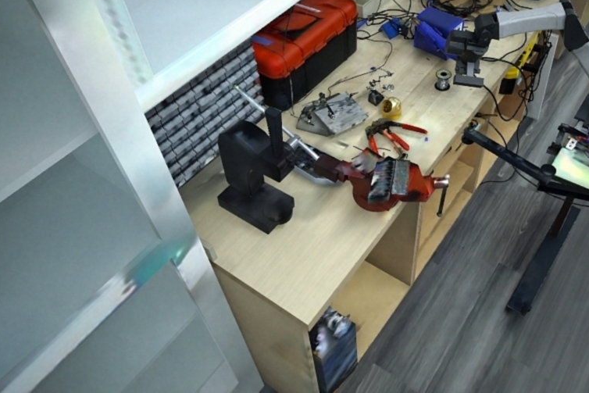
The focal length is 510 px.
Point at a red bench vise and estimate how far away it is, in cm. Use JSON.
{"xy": [371, 181], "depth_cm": 140.8}
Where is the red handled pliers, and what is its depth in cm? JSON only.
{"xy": [380, 123], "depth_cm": 170.3}
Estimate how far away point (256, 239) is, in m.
1.429
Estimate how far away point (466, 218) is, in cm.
258.9
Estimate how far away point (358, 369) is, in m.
2.106
